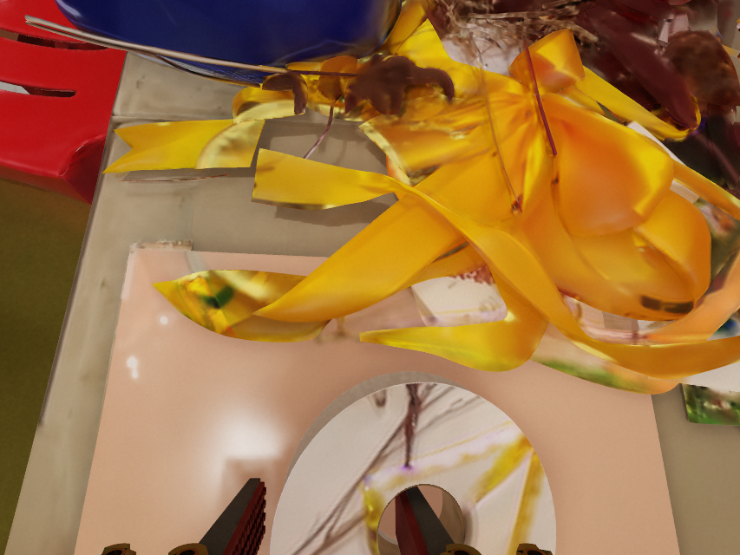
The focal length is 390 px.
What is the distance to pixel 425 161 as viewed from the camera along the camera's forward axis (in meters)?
0.21

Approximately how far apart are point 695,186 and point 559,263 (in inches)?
2.99

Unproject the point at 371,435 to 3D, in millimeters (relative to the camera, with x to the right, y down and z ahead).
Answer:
(0, 61, 152)

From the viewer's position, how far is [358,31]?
200 mm

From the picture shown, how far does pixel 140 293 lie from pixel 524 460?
194 mm

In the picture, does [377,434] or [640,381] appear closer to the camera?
[377,434]

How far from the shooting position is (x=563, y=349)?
0.21m

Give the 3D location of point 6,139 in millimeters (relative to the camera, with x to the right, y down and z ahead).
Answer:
(-413, -157, 416)

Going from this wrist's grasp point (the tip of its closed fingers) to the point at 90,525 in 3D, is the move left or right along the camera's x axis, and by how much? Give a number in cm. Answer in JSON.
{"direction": "left", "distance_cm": 10.7}

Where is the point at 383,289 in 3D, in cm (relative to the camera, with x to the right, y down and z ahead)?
(0.5, 0.5, 17.1)

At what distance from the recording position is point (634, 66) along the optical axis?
0.22 meters

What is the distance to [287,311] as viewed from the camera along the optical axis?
0.17 m

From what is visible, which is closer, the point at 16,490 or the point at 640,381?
the point at 640,381

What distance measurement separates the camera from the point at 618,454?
197 mm

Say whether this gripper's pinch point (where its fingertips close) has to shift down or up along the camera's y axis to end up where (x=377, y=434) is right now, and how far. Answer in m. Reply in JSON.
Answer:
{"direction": "up", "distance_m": 0.038}

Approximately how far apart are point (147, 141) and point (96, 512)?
0.611 ft

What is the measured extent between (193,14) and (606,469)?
30.7cm

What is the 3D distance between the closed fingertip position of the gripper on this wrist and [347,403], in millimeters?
43

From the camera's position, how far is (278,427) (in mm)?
185

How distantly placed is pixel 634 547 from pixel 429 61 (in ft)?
0.83

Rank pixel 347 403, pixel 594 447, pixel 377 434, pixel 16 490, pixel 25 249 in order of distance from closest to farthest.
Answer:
pixel 377 434, pixel 347 403, pixel 594 447, pixel 16 490, pixel 25 249

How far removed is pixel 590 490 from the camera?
0.19 meters

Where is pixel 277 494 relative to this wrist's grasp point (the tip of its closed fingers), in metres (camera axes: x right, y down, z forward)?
(-0.026, 0.002, 0.009)

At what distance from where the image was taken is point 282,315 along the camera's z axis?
170 mm

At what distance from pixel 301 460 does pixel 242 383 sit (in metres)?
0.06

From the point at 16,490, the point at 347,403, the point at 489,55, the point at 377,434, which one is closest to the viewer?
the point at 377,434

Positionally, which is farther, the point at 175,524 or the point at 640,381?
the point at 640,381
